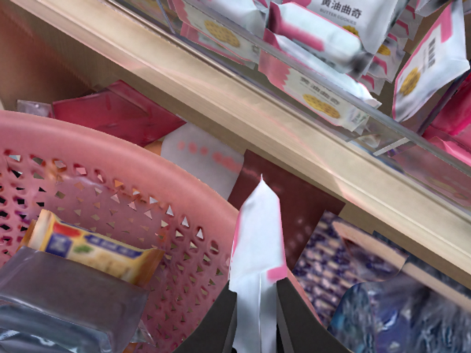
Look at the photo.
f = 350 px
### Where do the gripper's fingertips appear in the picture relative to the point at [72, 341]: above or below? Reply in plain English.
The gripper's fingertips appear above the point at [72, 341] in the picture.

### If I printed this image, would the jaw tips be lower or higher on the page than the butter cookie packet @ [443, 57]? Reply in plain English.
In the image, the jaw tips appear lower than the butter cookie packet @ [443, 57].

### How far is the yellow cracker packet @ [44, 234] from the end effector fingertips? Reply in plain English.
The yellow cracker packet @ [44, 234] is located 18.3 centimeters from the end effector's fingertips.

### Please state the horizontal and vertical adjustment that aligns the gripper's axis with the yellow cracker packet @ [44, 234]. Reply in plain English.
To center the yellow cracker packet @ [44, 234] on the tool axis, the gripper moves 14.1 centimeters left and 5.2 centimeters down.

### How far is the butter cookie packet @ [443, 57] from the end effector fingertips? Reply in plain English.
The butter cookie packet @ [443, 57] is located 17.7 centimeters from the end effector's fingertips.

